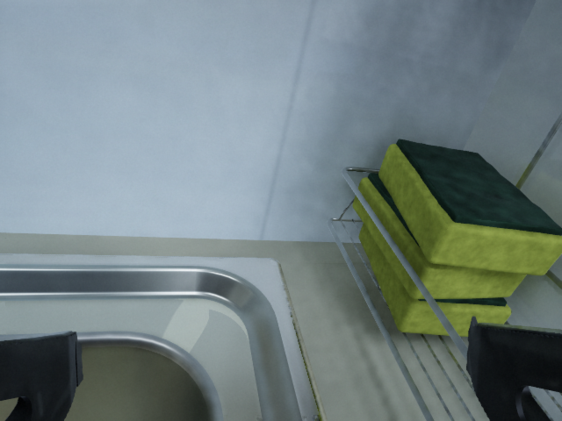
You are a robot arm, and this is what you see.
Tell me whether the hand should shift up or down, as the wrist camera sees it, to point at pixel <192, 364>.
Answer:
Down
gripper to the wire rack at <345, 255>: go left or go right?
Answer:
Right
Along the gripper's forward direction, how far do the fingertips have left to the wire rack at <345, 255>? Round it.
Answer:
20 cm
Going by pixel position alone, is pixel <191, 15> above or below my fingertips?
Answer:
Above
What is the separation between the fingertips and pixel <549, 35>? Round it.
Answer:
27 cm
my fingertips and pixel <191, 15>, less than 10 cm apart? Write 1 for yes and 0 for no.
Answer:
0
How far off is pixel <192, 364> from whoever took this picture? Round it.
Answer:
24 cm
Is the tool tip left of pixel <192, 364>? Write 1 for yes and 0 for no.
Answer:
0
